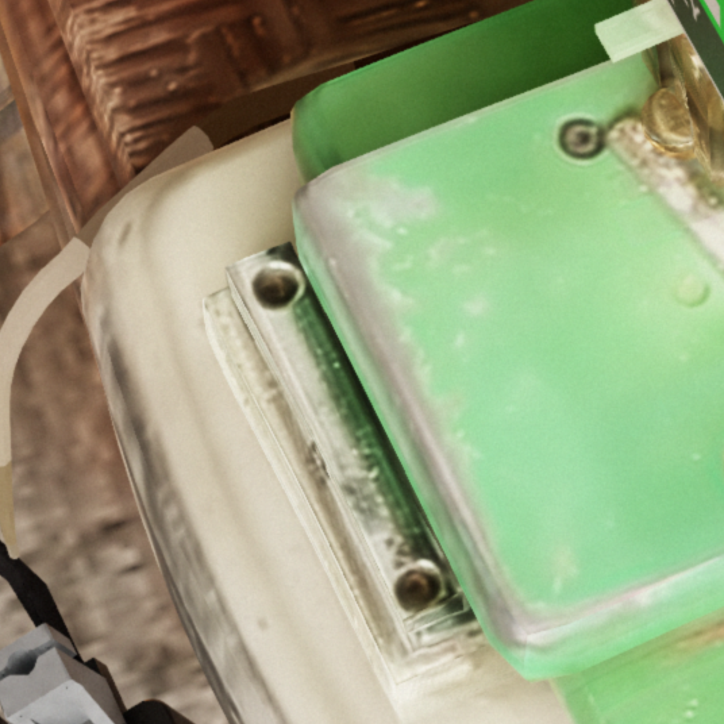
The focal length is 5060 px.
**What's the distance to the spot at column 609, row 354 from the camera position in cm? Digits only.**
100.6

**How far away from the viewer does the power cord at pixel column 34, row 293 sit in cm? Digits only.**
113.4

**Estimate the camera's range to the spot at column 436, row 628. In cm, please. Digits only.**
101.3

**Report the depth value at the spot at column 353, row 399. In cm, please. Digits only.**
103.1

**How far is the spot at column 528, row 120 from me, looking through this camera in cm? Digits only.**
103.4

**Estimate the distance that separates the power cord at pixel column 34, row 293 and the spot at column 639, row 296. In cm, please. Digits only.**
17.7

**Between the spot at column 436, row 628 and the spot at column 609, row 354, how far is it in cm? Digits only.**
6.5

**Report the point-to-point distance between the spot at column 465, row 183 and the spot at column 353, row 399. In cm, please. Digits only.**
5.0

